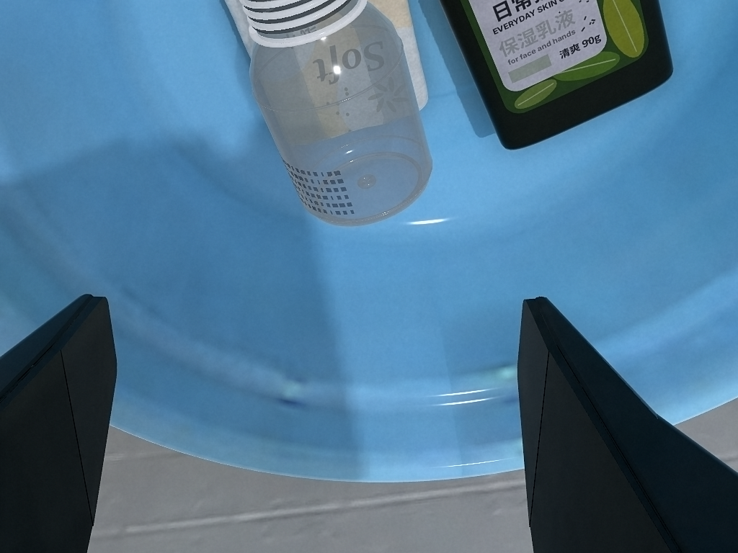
From where the camera stands, is the surface at (155, 78) or the clear plastic bottle @ (325, 88) closer?

clear plastic bottle @ (325, 88)

From where the camera stands, is the surface at (21, 410) or the surface at (730, 64) closer?

surface at (21, 410)

From where the camera stands, is the surface at (676, 370) or the surface at (470, 218) closer?

surface at (676, 370)

From where the camera stands, is the surface at (523, 376) or the surface at (85, 42) closer?

surface at (523, 376)

Estimate the real-world distance between the clear plastic bottle @ (325, 88) and the surface at (21, 410). In cm, please. A rough figure will do. Just the number.

12

Give me the direct distance from the surface at (155, 78) to the surface at (470, 218). In cm, please. A rough figure will do. Just the number.

12

